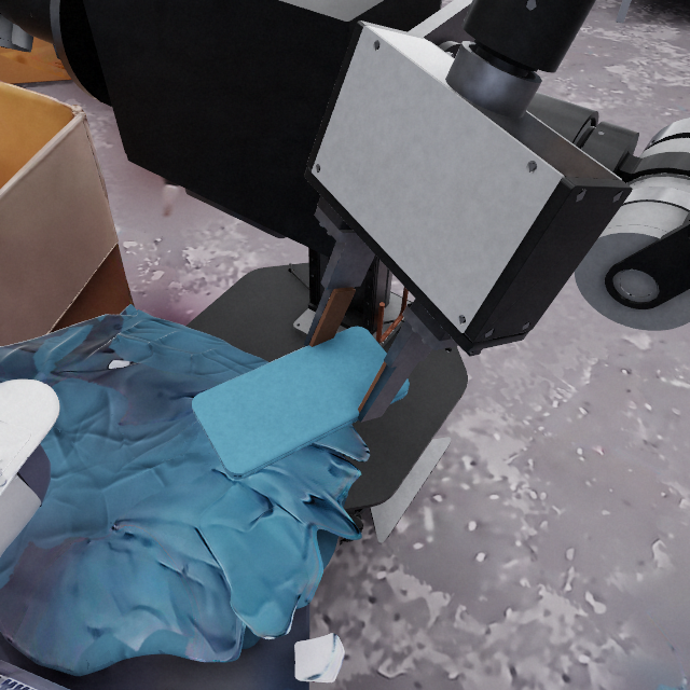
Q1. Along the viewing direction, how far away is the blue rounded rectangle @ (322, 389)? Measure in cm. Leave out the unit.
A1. 36.1

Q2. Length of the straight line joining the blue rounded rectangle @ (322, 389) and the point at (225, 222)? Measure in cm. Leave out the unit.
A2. 166.7

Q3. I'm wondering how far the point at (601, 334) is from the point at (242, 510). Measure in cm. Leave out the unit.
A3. 137.8

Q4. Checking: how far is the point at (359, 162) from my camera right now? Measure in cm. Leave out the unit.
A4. 30.4

